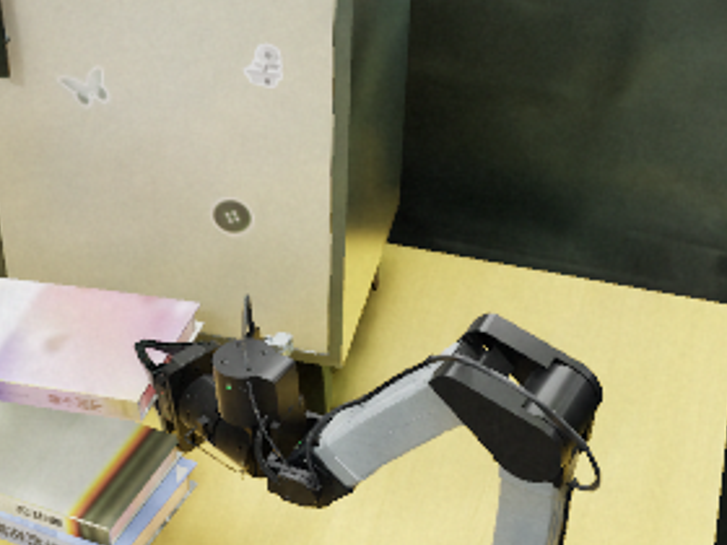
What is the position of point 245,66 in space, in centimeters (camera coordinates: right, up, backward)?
(-11.2, 19.6, -157.2)

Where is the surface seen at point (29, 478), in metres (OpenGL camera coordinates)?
(-0.351, -0.217, -1.709)

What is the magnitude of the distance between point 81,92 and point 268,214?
0.722 ft

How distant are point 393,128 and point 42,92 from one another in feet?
1.385

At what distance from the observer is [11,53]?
5.324 feet

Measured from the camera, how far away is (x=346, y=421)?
1417 mm

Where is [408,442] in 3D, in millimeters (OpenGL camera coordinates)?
(39, -145, -1380)

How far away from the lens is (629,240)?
7.460ft

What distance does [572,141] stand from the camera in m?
2.196

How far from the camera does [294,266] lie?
1.707m

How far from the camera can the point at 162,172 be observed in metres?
1.671

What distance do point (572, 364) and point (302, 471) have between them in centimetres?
27.6

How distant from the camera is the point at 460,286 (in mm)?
2088

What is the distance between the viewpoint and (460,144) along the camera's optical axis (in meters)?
2.264

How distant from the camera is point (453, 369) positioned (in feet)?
4.223
